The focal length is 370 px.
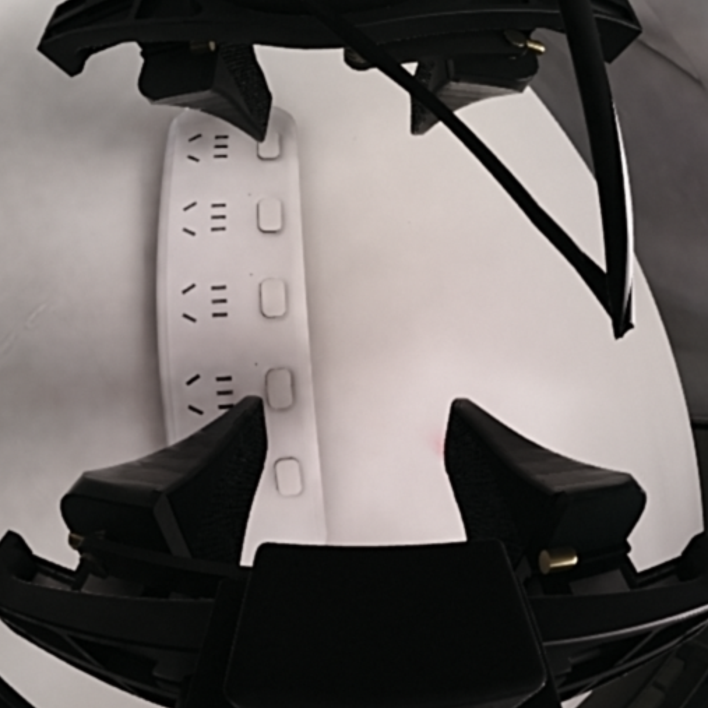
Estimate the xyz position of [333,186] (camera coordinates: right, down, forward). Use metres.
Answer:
(-0.012, -0.101, 0.209)

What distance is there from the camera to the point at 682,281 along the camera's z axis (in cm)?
48.5

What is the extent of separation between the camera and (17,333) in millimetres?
151

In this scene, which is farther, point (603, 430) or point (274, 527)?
point (603, 430)

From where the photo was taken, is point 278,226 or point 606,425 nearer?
point 278,226

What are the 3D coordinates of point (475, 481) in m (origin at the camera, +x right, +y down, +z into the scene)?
(0.032, 0.034, 0.092)

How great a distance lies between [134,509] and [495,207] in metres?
0.272

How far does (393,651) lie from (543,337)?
0.269m

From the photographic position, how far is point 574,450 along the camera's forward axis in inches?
10.05

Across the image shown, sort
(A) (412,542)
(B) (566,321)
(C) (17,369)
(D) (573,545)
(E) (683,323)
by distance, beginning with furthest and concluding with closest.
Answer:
(E) (683,323) → (B) (566,321) → (A) (412,542) → (C) (17,369) → (D) (573,545)

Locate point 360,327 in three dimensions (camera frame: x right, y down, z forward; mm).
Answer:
(4, -15, 209)

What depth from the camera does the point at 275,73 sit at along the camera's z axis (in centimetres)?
20.2

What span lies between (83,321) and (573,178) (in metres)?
0.394

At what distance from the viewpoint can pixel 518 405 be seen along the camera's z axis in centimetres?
23.9

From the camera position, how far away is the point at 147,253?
17.7 centimetres

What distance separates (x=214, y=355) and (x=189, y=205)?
0.075 meters

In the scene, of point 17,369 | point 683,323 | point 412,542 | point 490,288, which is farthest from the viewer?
point 683,323

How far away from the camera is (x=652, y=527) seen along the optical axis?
0.299 meters

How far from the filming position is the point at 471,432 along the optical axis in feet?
0.312

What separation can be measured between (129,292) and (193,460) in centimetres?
14.5

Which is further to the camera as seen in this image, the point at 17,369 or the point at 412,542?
the point at 412,542

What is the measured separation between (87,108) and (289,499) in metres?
0.275

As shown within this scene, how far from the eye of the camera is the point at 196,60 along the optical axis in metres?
0.073
